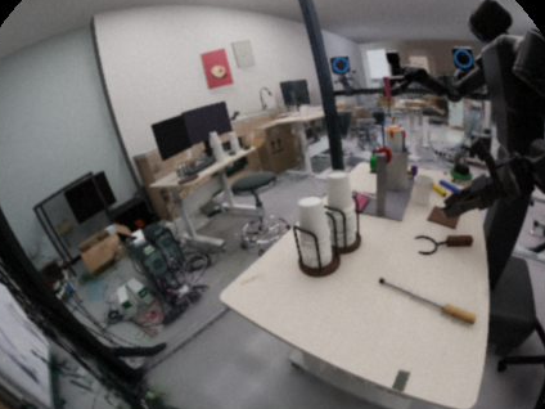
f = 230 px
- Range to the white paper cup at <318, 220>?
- about 18.7 inches
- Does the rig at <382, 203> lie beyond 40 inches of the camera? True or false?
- false
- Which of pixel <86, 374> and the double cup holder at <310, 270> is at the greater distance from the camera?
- pixel <86, 374>
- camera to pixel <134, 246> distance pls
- about 55.5 inches
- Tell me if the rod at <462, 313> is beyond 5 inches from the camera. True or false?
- true
